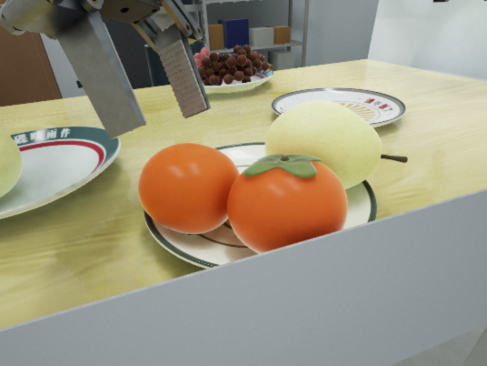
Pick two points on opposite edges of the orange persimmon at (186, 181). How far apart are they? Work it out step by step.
Physical span ≈ 6.3 cm
Edge pixels: (174, 230), (197, 143)
Span in pixels = √((197 − 174)² + (230 − 143)²) = 90 px
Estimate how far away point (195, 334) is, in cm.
14.4
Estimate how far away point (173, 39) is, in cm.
22.4
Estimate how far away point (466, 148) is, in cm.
31.2
